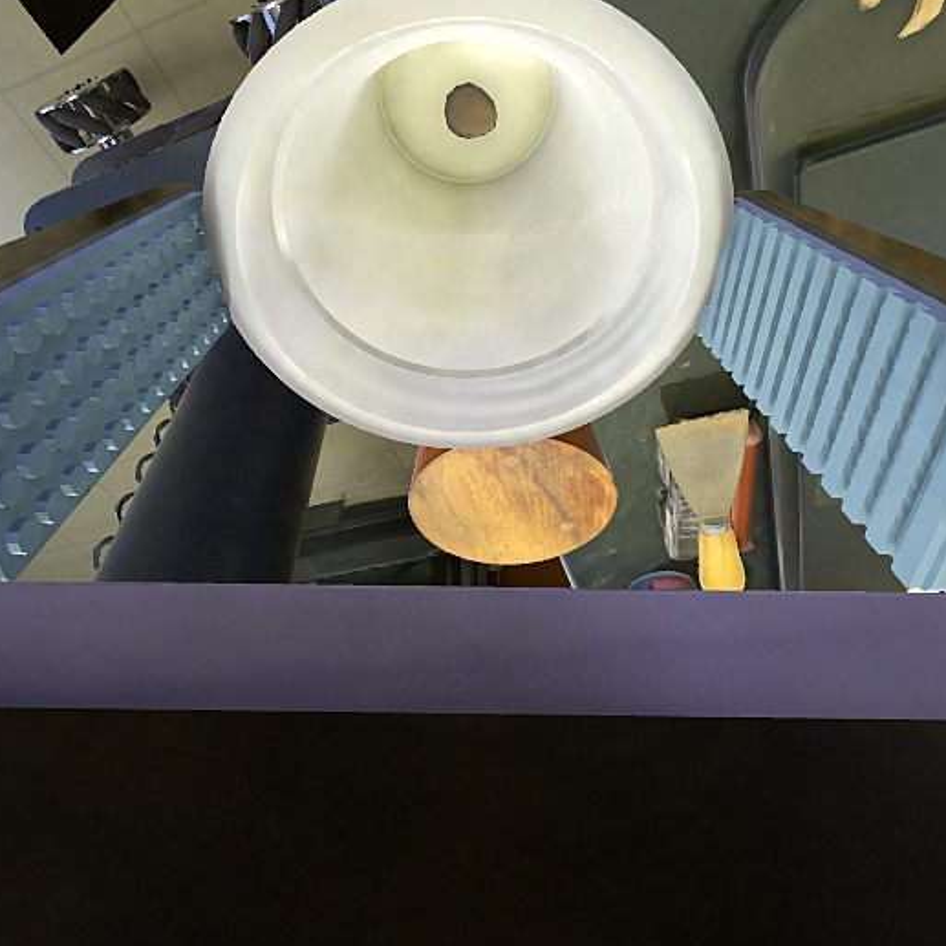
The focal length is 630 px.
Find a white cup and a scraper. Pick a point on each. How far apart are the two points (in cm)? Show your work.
White cup: pixel (432, 326), depth ≈ 13.3 cm
Scraper: pixel (687, 445), depth ≈ 34.5 cm
Offset across the image ≈ 13.8 cm
Depth offset = 34.5 - 13.3 = 21.2 cm
Total distance = sqrt(offset across the image^2 + depth offset^2) = sqrt(13.8^2 + 21.2^2) = 25.3 cm
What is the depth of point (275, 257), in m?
0.109
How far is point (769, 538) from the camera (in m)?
0.448
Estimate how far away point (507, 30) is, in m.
0.088
